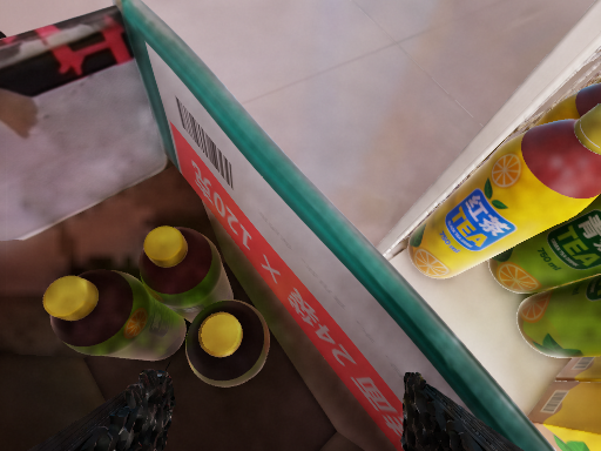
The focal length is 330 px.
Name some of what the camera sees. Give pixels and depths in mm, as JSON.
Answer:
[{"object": "yellow bottle", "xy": [533, 182], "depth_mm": 229}]

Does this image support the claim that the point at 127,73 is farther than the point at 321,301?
Yes

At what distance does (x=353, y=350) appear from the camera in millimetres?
149

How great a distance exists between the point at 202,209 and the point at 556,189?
0.30 metres

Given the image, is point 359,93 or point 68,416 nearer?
point 68,416

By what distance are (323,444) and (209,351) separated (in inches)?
11.51

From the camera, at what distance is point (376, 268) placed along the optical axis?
0.324 ft

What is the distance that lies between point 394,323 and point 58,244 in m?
0.25

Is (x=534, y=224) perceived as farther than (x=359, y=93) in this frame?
No

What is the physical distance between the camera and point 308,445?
1.396ft

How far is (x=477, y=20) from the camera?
0.85 m

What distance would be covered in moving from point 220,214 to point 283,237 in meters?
0.08

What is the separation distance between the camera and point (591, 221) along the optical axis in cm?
28.4

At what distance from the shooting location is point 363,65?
0.74 m

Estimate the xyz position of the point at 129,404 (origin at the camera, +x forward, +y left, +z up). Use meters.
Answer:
(0.068, 0.036, -0.037)

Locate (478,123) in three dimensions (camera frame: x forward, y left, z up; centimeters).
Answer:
(70.0, -37.9, 21.6)

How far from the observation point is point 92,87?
0.17 metres

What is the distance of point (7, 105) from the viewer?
14.8 centimetres
